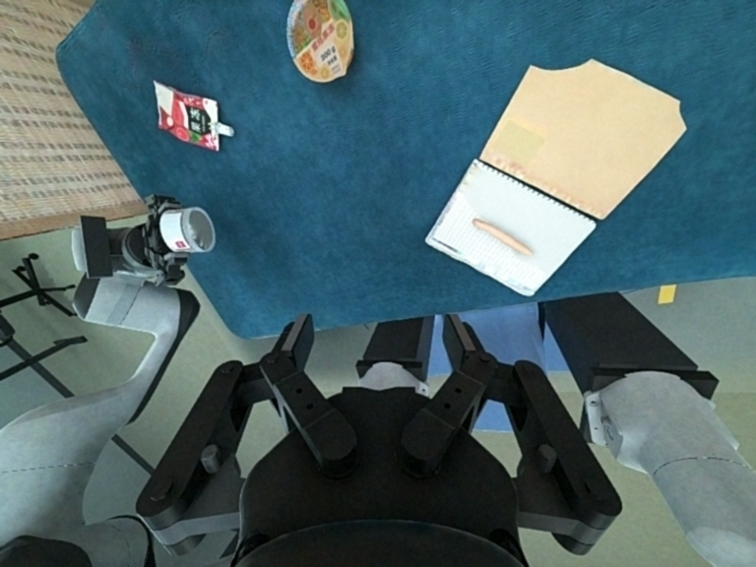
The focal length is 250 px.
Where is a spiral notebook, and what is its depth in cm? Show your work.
Pixel: (560, 148)
Endpoints: (491, 134), (613, 208)
Size in the image = √((613 − 491)² + (208 − 134)²) = 143 px
True size ≈ 20.7 cm
Depth = focal length × true size ÷ size in the image = 250 × 20.7 ÷ 143 = 36.2 cm
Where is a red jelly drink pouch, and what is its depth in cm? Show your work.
Pixel: (181, 110)
Endpoints: (178, 137), (192, 95)
Size in the image = √((192 − 178)² + (137 − 95)²) = 44 px
True size ≈ 8.0 cm
Depth = focal length × true size ÷ size in the image = 250 × 8.0 ÷ 44 = 45.5 cm
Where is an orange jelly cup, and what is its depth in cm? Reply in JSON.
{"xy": [321, 60], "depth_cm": 33.6}
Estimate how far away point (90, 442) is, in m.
0.360
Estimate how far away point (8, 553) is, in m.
0.261
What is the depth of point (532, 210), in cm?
39.4
